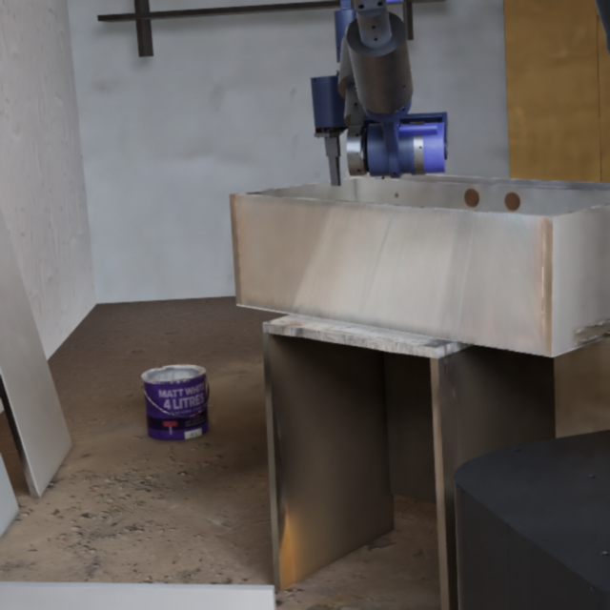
nearest pick (the purple paint can @ (183, 410), the surface at (490, 340)) = surface at (490, 340)
est. distance the purple paint can @ (183, 410) to the surface at (382, 417) (feet) = 3.1
the surface at (7, 233) camera distance (feet) = 10.8
